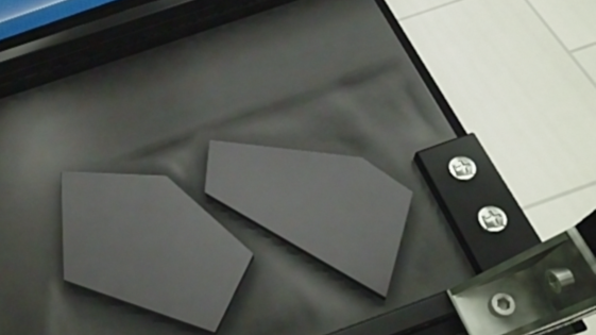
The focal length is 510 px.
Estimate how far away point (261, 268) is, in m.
0.18
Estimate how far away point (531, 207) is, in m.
0.94
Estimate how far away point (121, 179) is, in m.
0.20
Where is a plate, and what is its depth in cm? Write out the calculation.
Position in the image: (176, 268)
Opposite edges: (126, 304), (169, 179)
Apparent size = √((169 − 126)² + (304 − 179)²) = 132 px
Physical size ≈ 4.9 cm
Distance = focal length × physical size / apparent size = 510 × 4.9 / 132 = 18.9 cm
